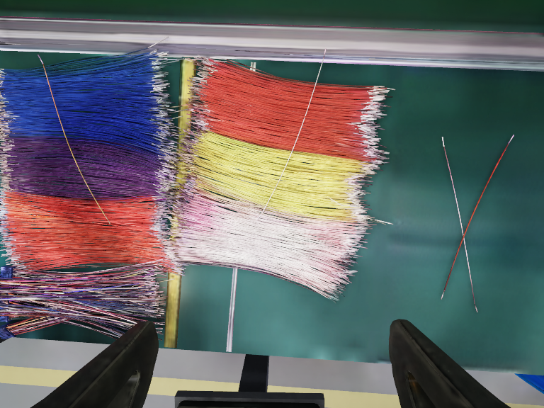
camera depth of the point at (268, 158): 37 cm
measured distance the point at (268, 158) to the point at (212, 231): 13 cm
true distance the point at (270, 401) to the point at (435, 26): 55 cm
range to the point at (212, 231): 37 cm
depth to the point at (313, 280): 37 cm
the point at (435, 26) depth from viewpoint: 36 cm
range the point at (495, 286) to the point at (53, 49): 69 cm
